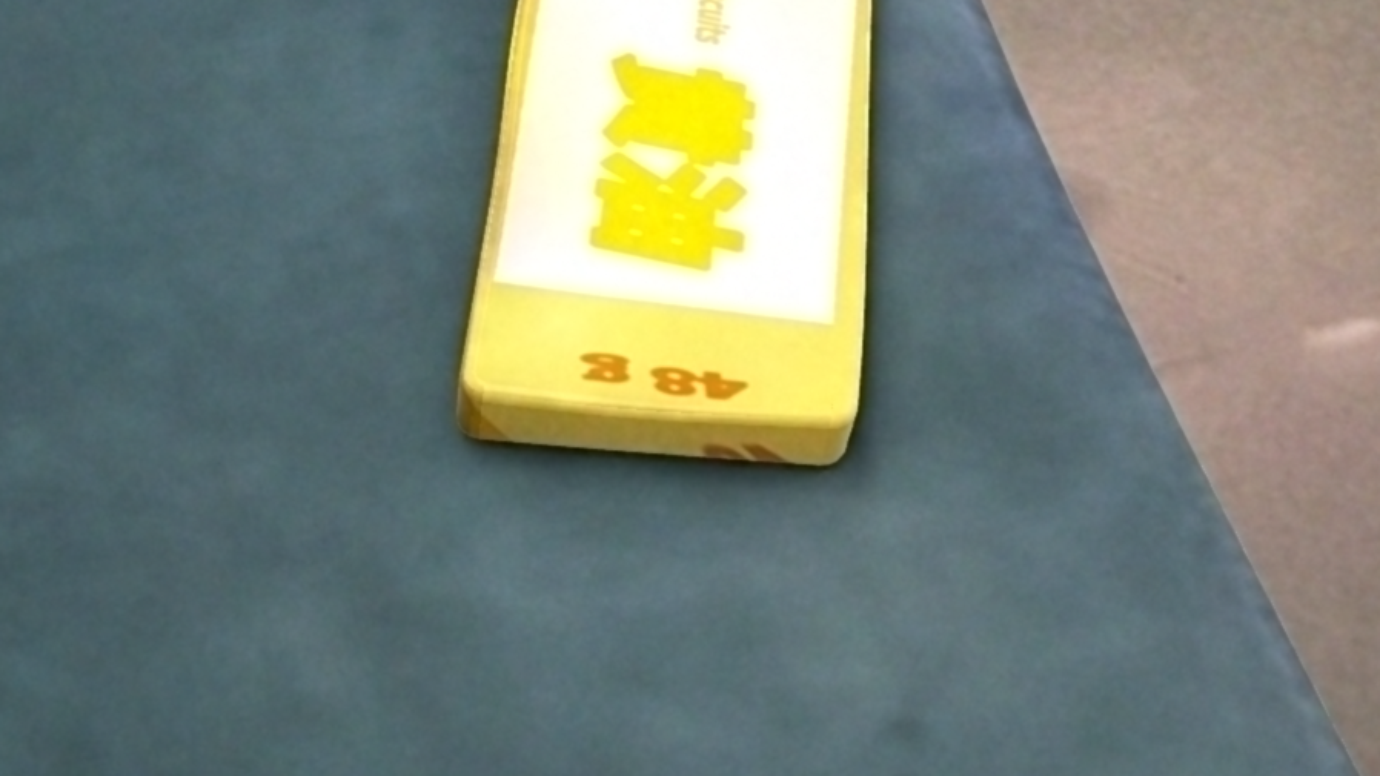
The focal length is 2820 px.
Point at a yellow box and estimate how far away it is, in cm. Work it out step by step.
Pixel: (663, 149)
Edge pixels: (498, 152), (866, 180)
Size in the image = √((866 - 498)² + (180 - 152)²) = 369 px
Real size ≈ 7.7 cm
Depth = focal length × real size / size in the image = 2820 × 7.7 / 369 = 58.8 cm
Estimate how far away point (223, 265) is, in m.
0.586
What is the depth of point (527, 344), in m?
0.560
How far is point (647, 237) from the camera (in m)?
0.580
